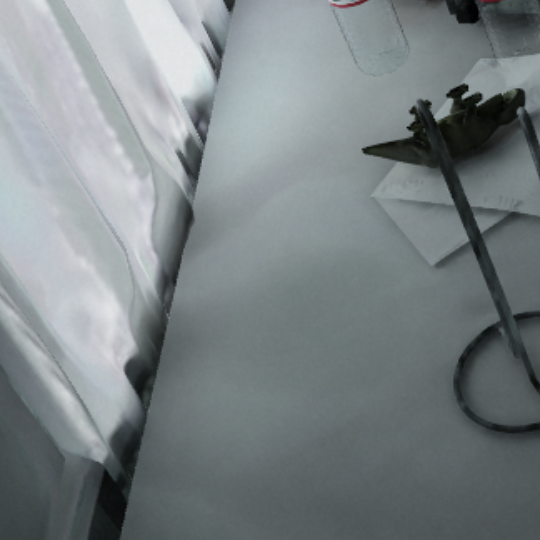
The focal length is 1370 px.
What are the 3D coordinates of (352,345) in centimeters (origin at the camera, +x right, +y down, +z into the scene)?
(7.2, 6.6, 120.6)

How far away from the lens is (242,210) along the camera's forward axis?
1412mm

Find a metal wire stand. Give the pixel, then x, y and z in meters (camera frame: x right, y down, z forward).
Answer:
(425, 115), at (0.106, -0.104, 0.927)

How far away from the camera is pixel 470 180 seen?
1.29 metres

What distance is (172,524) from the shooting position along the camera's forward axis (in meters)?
1.14

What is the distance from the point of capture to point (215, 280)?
1.35 m

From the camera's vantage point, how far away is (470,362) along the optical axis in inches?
44.73

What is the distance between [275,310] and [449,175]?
0.33m

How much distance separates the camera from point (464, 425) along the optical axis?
1091 millimetres

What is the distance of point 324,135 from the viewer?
1454 mm

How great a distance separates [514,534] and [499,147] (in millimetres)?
440

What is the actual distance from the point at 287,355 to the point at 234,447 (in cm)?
10.1

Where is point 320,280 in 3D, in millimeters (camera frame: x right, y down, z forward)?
(47, 10, 1285)

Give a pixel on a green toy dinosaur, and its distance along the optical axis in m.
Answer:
(467,120), 1.286 m

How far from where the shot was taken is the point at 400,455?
3.592 ft

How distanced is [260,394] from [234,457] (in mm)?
67
